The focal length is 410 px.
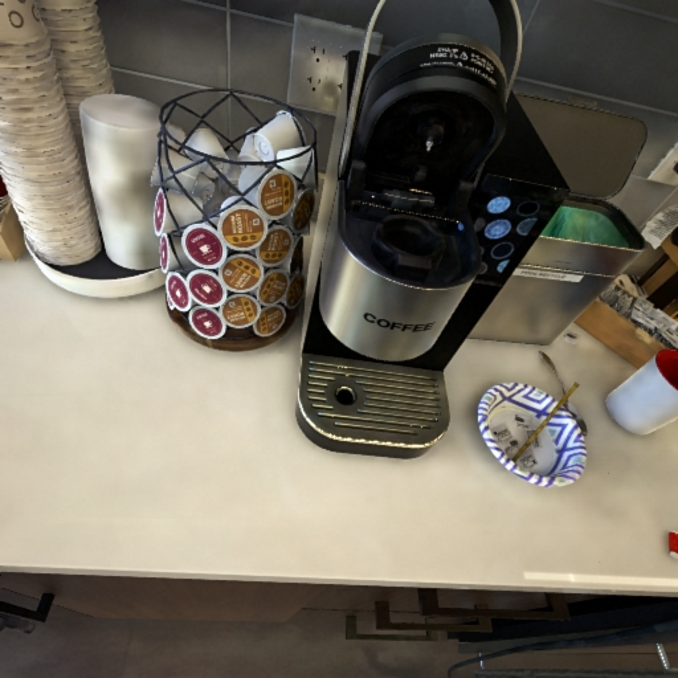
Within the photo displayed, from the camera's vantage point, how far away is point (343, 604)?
0.776 m

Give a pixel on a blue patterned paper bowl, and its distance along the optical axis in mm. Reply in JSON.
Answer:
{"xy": [559, 438], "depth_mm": 584}

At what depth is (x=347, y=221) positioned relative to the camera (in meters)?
0.354

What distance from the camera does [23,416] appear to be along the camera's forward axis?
473mm

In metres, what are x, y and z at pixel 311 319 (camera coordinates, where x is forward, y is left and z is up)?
(0.503, 0.033, 0.024)

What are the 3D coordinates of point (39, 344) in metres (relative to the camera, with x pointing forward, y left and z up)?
(0.531, 0.387, -0.008)

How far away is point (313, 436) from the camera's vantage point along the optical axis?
19.96 inches

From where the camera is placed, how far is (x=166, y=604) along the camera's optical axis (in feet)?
2.401

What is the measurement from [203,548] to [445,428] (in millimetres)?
311

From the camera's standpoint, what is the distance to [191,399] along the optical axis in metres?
0.526

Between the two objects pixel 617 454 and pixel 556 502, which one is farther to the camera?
pixel 617 454

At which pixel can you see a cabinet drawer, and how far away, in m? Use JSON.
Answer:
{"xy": [387, 601], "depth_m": 0.726}

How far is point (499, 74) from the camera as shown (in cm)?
28.7

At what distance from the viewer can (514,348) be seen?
69.5 cm

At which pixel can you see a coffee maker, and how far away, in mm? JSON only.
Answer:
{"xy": [440, 158], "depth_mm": 349}

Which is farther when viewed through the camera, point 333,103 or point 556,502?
point 333,103

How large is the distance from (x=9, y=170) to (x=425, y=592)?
733 millimetres

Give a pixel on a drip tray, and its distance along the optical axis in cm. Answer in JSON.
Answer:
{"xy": [384, 419], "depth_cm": 51.4}

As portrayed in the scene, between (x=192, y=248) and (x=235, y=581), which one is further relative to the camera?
(x=235, y=581)

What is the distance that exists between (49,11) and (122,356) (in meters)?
0.387

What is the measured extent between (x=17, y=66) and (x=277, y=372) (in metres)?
0.425

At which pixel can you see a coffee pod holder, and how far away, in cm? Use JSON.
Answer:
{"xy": [191, 187], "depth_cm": 46.4}
